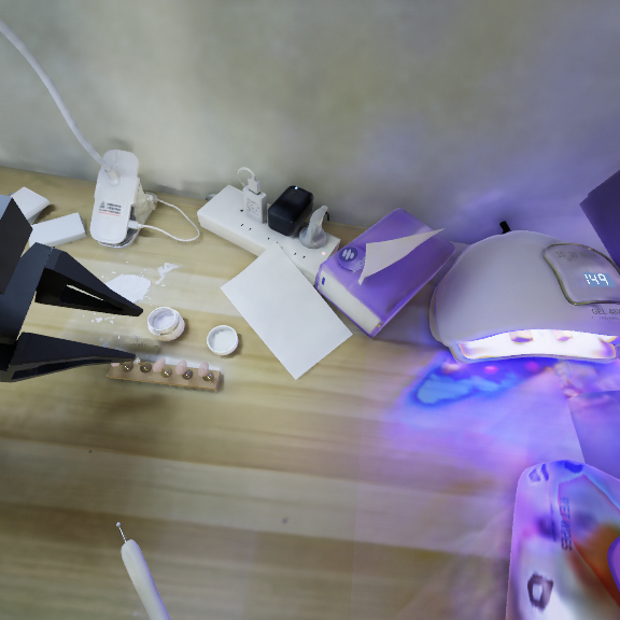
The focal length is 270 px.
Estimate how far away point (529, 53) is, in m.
0.25
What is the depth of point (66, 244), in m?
0.36
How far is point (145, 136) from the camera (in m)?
0.37
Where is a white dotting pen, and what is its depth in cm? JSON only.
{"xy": [132, 561], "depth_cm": 15.3}
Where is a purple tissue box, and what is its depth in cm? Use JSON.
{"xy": [403, 245], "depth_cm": 27.5}
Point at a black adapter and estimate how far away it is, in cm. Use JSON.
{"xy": [283, 212], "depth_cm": 34.3}
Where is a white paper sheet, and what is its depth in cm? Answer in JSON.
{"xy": [295, 303], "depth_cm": 34.5}
